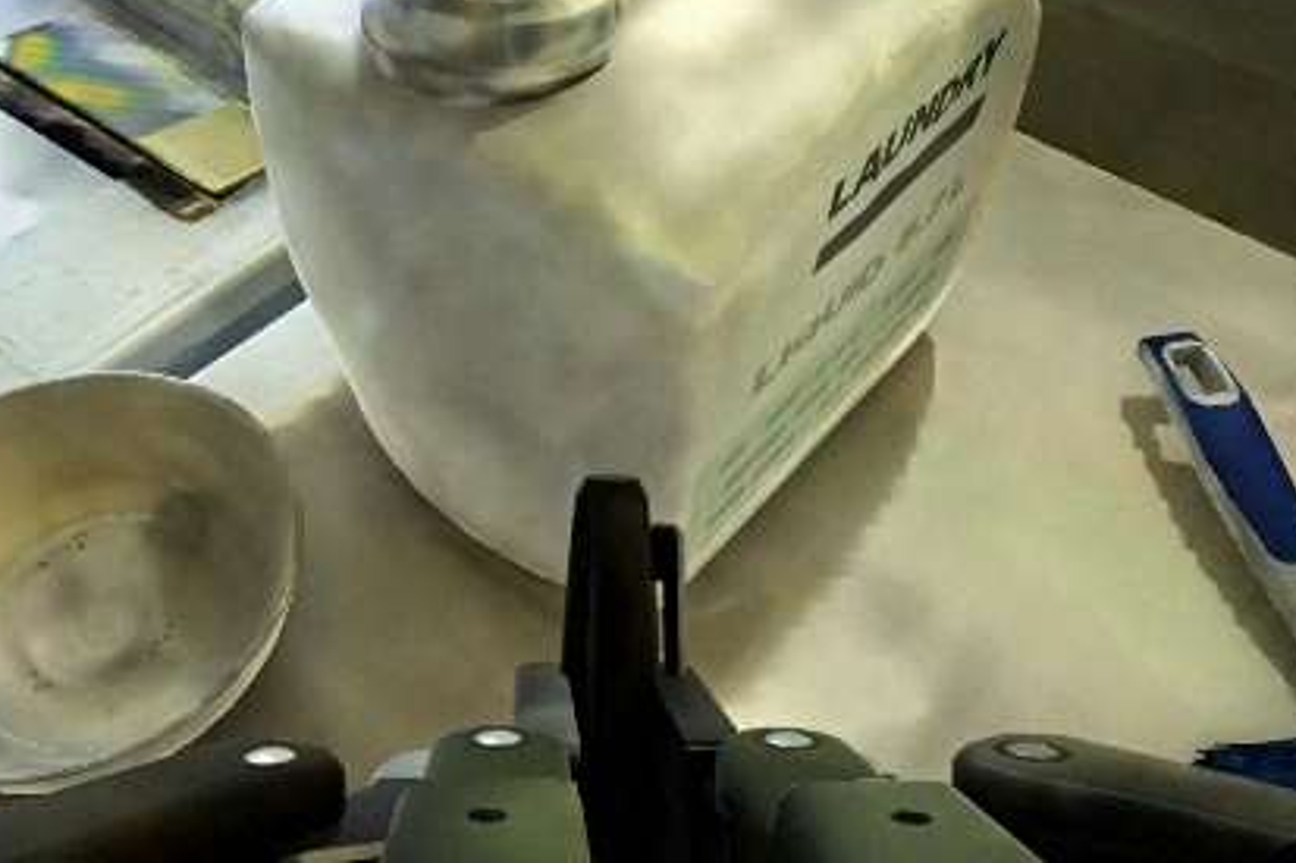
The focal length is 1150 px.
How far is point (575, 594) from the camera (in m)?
0.130
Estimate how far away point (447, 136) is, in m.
0.257
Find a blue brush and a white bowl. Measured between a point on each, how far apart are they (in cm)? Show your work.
Blue brush: at (1278, 531), depth ≈ 37.3 cm
White bowl: at (120, 535), depth ≈ 39.7 cm
Difference in the image plane ≈ 38.3 cm
Depth difference = 39.7 - 37.3 = 2.4 cm
Straight-line distance = sqrt(difference in the image plane^2 + depth difference^2) = sqrt(38.3^2 + 2.4^2) = 38.4 cm
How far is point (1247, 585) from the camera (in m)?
0.394
